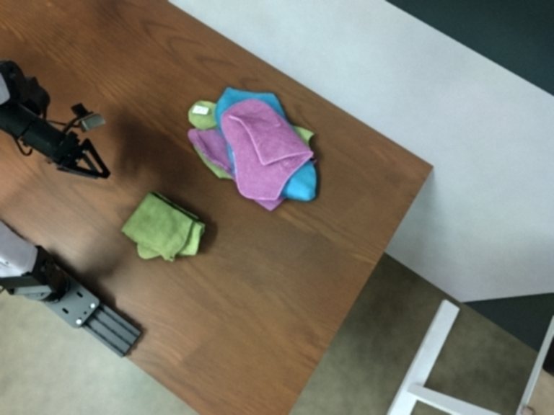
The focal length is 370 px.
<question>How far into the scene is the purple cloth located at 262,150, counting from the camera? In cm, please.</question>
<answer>I'd estimate 85.2 centimetres.</answer>
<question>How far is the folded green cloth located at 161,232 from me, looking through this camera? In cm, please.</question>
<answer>80.5 centimetres from the camera.</answer>
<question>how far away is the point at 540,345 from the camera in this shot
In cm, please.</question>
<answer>Somewhere near 149.8 centimetres.</answer>
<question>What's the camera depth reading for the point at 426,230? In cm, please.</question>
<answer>126.9 centimetres, roughly.</answer>
